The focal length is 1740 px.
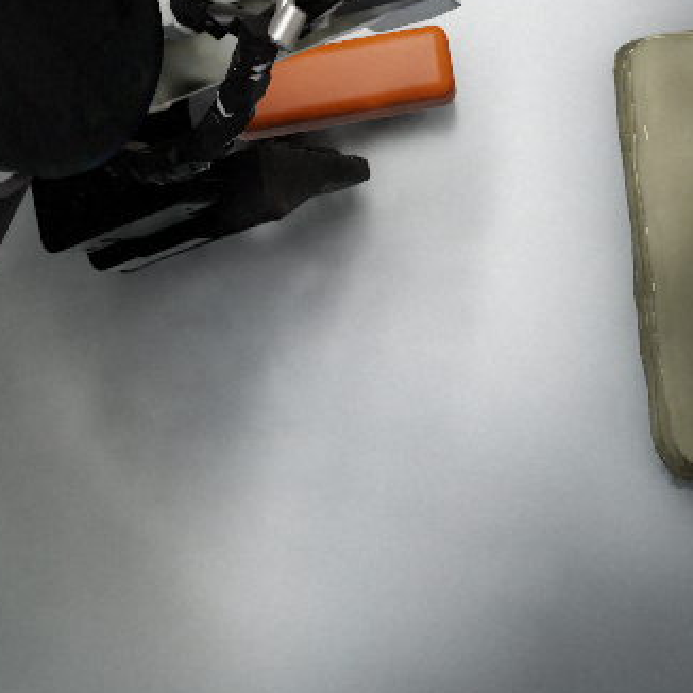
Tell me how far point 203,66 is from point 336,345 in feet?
0.446

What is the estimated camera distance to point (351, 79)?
0.547 metres

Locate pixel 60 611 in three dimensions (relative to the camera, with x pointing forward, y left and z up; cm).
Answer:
(56.4, 9.2, -8.6)

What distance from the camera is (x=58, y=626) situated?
564 millimetres

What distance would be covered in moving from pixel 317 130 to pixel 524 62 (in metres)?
0.071

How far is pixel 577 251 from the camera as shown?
1.824 feet

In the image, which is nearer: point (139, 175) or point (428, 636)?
point (139, 175)

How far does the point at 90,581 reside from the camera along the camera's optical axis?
56.4cm

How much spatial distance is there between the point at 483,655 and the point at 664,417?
0.312 ft

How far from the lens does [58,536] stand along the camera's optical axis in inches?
22.29

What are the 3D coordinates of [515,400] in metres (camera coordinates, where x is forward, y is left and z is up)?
(0.554, -0.054, -0.017)

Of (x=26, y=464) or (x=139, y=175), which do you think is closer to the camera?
(x=139, y=175)

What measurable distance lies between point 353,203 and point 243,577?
0.414 feet

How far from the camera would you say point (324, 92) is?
0.548 meters

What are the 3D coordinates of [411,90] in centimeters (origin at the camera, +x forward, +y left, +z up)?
(54.5, -2.0, 8.0)

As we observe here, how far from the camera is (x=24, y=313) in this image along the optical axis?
0.574m

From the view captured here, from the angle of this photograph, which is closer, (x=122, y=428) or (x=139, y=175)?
(x=139, y=175)

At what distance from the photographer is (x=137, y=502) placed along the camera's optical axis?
1.852 feet

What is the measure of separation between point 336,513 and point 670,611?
0.362 feet

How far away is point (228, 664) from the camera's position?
557 millimetres

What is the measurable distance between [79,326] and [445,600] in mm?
149
